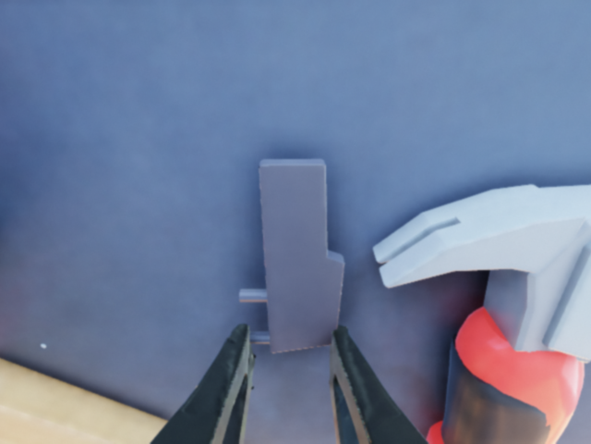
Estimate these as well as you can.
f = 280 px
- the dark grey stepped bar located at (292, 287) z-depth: 0.082 m
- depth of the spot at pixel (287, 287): 0.082 m
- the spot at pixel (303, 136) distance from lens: 0.077 m
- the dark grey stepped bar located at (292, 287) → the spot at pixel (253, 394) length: 0.082 m
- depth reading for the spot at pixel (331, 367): 0.093 m
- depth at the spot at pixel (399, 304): 0.106 m
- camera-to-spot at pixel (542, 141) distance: 0.079 m
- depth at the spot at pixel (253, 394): 0.132 m
